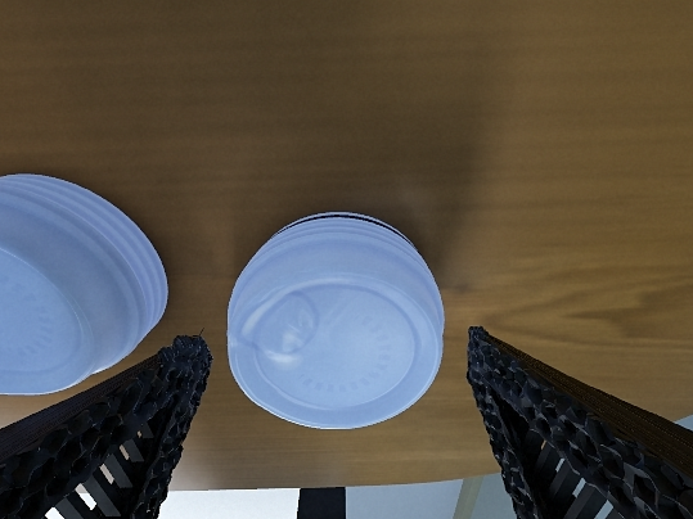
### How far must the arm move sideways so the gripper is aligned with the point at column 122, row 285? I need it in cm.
7.7 centimetres to the left

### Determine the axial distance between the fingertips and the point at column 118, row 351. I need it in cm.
approx. 0.9 centimetres

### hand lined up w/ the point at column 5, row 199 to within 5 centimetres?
no

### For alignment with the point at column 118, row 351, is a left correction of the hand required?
yes

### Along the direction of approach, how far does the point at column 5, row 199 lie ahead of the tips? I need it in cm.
approx. 1.1 centimetres

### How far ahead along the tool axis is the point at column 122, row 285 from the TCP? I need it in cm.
approx. 1.0 centimetres

